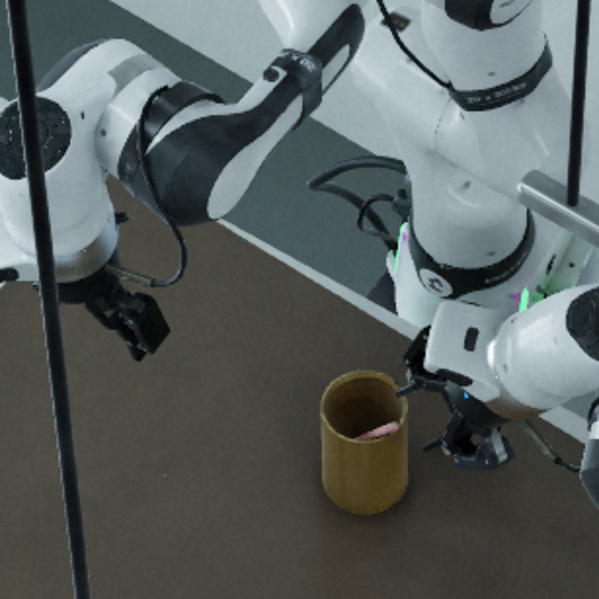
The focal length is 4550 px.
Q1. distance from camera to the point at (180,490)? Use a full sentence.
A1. Judging by eye, the point at (180,490) is 4.31 m from the camera.

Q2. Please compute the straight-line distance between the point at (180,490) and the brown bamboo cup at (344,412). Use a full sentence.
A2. Going straight from the point at (180,490) to the brown bamboo cup at (344,412) covers 0.18 m.

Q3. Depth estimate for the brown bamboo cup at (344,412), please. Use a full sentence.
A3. Seen from the camera, the brown bamboo cup at (344,412) lies at a depth of 4.27 m.

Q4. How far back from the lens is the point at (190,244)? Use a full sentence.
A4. The scene depth at the point at (190,244) is 4.47 m.

